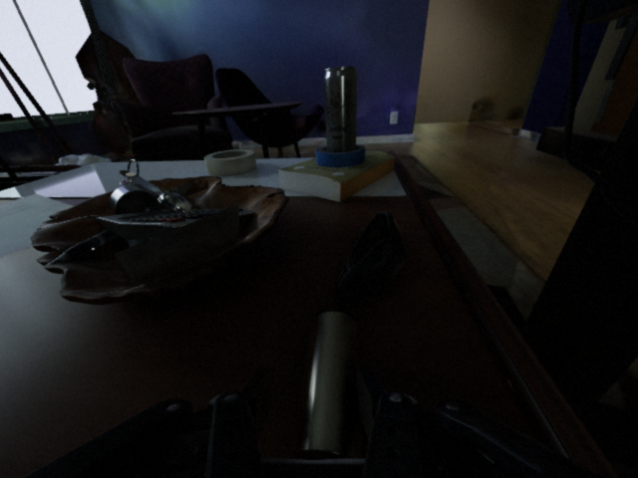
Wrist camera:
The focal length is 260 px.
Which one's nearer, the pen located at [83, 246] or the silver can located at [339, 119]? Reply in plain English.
Depth-wise, of the pen located at [83, 246] and the silver can located at [339, 119], the nearer is the pen.

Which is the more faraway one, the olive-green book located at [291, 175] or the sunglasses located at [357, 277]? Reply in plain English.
When the olive-green book located at [291, 175] and the sunglasses located at [357, 277] are compared by camera distance, the farther is the olive-green book.

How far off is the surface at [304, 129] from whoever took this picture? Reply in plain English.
Looking through the camera, the surface at [304, 129] is about 191.4 cm away.

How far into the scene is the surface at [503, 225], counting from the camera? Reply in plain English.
Relative to the camera, the surface at [503, 225] sits at a depth of 118.7 cm.

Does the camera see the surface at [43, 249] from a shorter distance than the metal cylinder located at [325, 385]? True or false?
False.

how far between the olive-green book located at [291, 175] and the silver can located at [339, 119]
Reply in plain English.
From the olive-green book located at [291, 175] to the silver can located at [339, 119] it is 13.0 cm.

